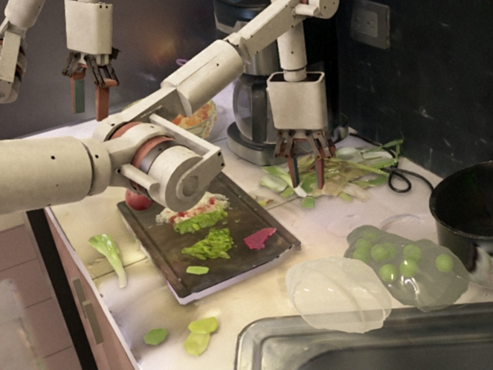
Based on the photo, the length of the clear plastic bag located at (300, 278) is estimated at 5.6 in.
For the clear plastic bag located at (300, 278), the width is 3.9 in.
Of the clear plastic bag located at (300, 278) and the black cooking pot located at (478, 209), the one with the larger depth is the black cooking pot.
